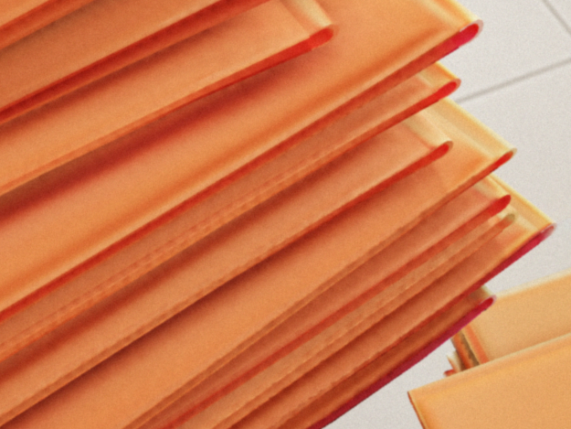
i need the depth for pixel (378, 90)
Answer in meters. 0.225 metres
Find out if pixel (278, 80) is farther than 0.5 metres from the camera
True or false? false
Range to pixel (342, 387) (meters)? 0.312 metres
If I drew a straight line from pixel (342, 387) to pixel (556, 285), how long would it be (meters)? 0.395 metres
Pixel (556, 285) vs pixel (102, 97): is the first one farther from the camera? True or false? true
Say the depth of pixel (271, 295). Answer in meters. 0.252 metres
